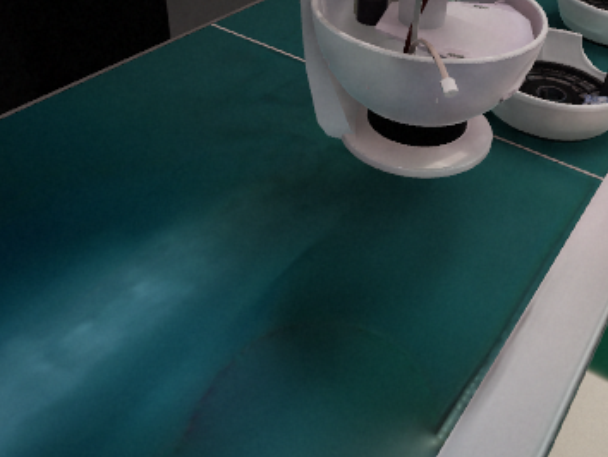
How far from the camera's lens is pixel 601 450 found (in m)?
0.29

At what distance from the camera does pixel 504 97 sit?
0.32 m

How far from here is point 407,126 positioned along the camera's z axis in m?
0.35

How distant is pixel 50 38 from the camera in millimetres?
608

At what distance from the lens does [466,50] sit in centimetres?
31.1

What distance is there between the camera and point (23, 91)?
2.132 ft

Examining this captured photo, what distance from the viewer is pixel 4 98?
68.1cm
